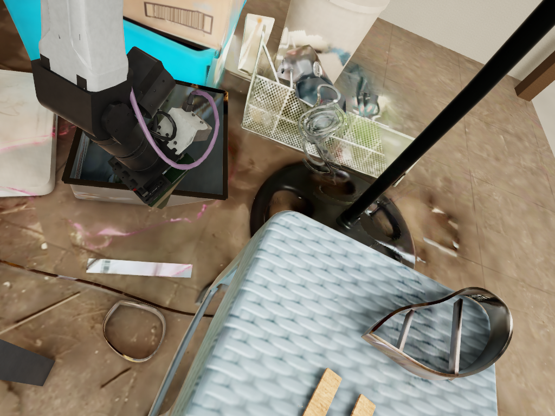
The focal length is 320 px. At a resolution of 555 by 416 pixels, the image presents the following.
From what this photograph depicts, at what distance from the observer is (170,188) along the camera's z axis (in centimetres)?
51.0

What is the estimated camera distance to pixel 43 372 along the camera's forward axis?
1.848ft

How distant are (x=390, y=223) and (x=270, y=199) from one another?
376 millimetres

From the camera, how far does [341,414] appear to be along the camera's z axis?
263 mm

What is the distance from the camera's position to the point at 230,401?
0.243 metres

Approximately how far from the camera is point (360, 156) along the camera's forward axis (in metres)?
1.045

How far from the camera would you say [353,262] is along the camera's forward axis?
0.339 m

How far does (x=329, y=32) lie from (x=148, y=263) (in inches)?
34.05

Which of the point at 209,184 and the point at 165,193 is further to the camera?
the point at 209,184

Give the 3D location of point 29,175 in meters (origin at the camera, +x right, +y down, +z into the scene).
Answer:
(-0.554, -0.073, 0.721)

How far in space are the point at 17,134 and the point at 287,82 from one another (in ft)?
2.797

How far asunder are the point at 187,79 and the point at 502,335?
32.27 inches

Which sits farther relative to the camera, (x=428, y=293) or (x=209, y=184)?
(x=209, y=184)

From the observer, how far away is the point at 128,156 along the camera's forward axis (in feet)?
1.432

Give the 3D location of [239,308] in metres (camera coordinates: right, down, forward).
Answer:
(-0.033, 0.087, 0.281)

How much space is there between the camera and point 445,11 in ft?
5.493

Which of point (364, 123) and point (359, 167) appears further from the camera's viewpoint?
point (359, 167)
